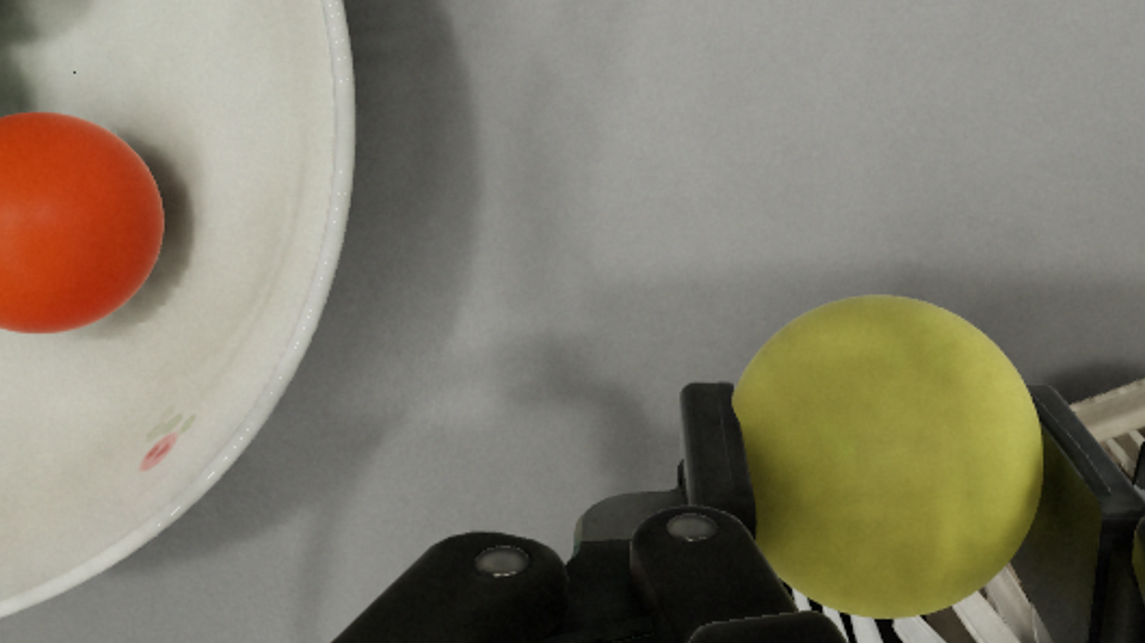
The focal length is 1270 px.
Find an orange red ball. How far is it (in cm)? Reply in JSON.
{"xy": [76, 200], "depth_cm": 21.3}
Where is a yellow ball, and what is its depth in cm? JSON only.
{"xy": [862, 460], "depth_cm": 14.1}
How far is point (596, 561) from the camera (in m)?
0.13
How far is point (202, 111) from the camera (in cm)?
24.2
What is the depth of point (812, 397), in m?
0.15
